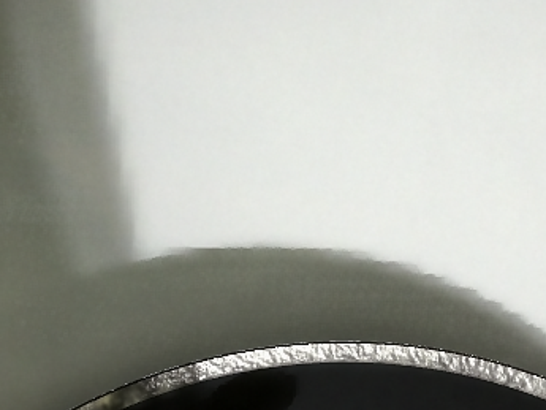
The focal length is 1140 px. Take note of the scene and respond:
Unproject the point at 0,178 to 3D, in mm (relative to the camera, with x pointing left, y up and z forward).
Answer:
(58, 6, 249)

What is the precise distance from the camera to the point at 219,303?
0.787 ft

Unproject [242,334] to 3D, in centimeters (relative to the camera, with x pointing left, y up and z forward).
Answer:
(0.6, -2.7, 23.8)

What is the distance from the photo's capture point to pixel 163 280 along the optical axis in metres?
0.241

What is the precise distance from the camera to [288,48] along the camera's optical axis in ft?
0.851

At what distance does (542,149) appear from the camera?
0.251 meters

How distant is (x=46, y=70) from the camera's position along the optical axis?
257mm

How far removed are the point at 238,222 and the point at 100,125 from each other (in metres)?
0.037

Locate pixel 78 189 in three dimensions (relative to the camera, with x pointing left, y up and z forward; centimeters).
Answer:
(4.1, 0.3, 24.8)

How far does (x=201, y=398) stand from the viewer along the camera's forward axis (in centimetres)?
20.3

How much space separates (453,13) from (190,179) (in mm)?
72

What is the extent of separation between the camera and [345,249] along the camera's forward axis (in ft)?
0.800

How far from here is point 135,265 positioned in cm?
24.3

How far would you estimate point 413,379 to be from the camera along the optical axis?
0.203 m
